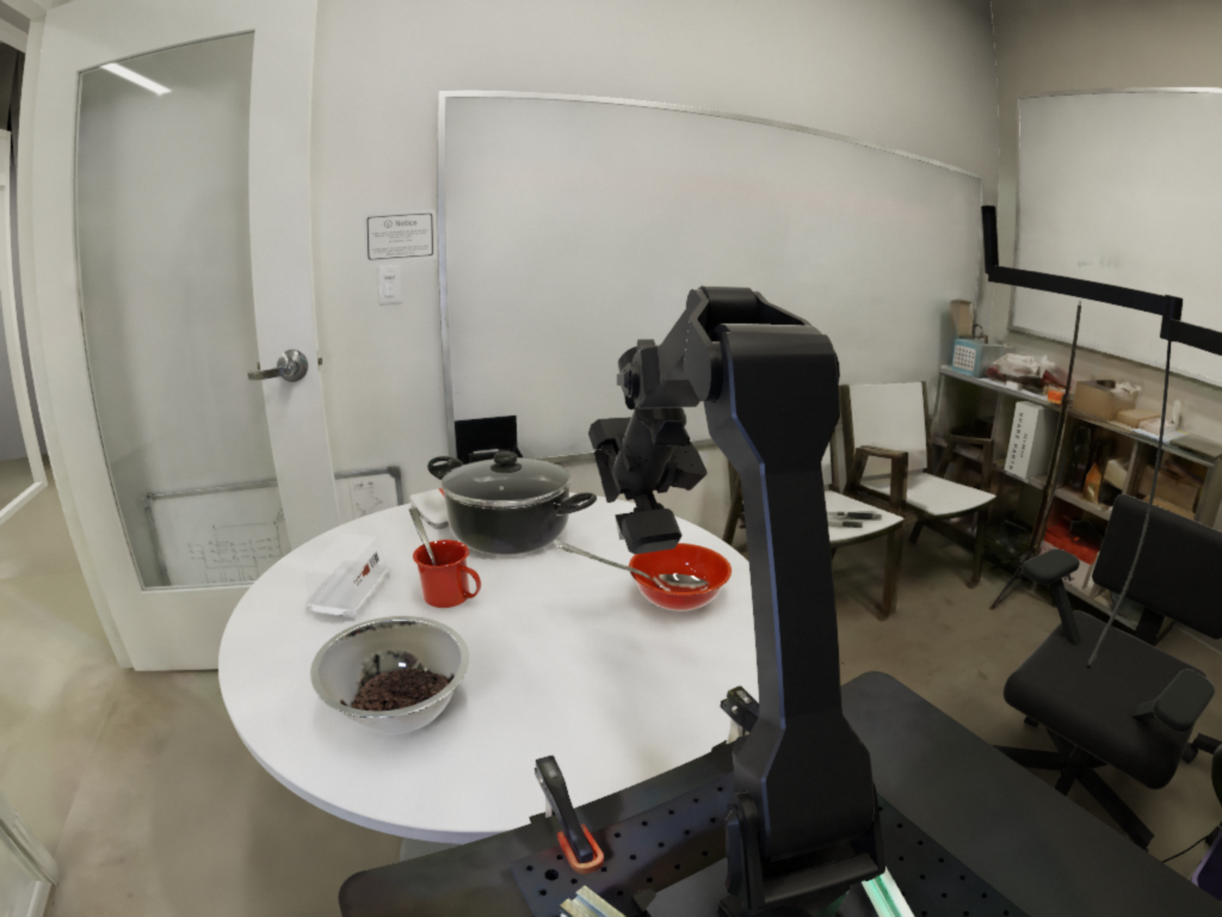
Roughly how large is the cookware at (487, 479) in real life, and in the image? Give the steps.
Actual span: about 24.8 cm
Edge pixels: (441, 479), (571, 479)
Span in pixels = 571 - 441 = 130 px
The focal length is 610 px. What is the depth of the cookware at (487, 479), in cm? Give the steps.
Depth = focal length * actual span / span in pixels = 610 * 24.8 / 130 = 116.4 cm
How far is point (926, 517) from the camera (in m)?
2.008
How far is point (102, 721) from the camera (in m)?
1.354
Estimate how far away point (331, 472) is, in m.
1.638
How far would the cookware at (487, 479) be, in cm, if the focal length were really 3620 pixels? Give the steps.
Depth = focal length * actual span / span in pixels = 3620 * 24.8 / 130 = 690.6 cm
